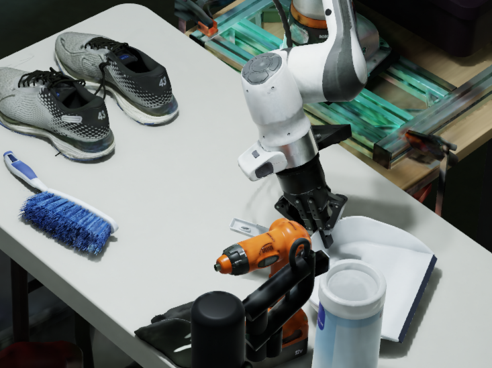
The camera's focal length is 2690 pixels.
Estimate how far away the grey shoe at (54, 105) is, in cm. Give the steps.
True size ≈ 11.8 cm
Edge pixels: (40, 135), (69, 76)
Size in pixels = √((69 - 40)² + (135 - 76)²) = 66 px
Depth = focal length × true size / size in pixels = 2690 × 11.8 / 66 = 480.9 cm
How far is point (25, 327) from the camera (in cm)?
519.5
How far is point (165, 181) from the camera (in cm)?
469.4
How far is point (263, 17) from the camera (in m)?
5.269
